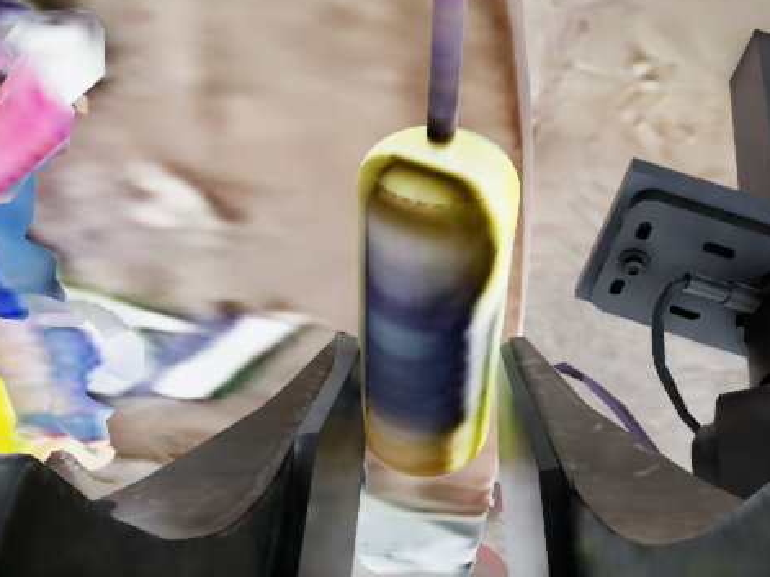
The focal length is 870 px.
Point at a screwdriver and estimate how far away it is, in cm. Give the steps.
Position in the image: (448, 295)
Edges: (356, 233), (514, 233)
Size in the image = 514 − 356 = 158 px
Physical size ≈ 2.2 cm
Depth = focal length × physical size / size in the image = 870 × 2.2 / 158 = 12.1 cm
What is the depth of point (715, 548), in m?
0.042
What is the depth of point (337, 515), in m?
0.115
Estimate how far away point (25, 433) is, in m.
0.256
